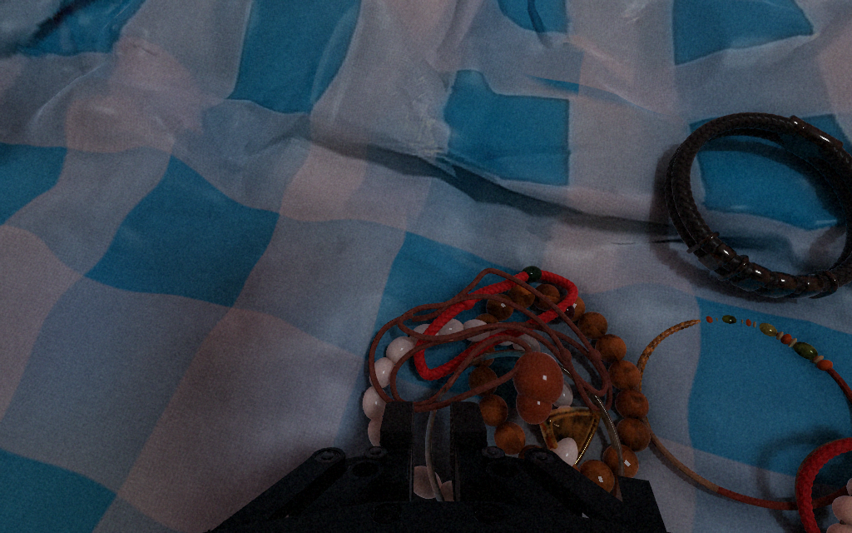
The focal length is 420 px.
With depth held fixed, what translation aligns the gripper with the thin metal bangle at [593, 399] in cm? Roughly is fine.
5 to the right; 0 up
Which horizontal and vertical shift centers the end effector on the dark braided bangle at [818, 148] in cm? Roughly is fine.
15 to the right; 9 up
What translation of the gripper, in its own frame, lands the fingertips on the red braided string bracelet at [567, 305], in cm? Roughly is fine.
5 to the right; 3 up; 4 forward
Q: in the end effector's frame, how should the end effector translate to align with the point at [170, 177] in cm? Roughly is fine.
11 to the left; 8 up
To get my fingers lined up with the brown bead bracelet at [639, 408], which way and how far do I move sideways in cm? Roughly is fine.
7 to the right
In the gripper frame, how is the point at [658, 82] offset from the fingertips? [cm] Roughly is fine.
12 to the right; 13 up; 11 forward
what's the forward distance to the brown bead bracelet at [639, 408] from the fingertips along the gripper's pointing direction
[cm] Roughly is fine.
2
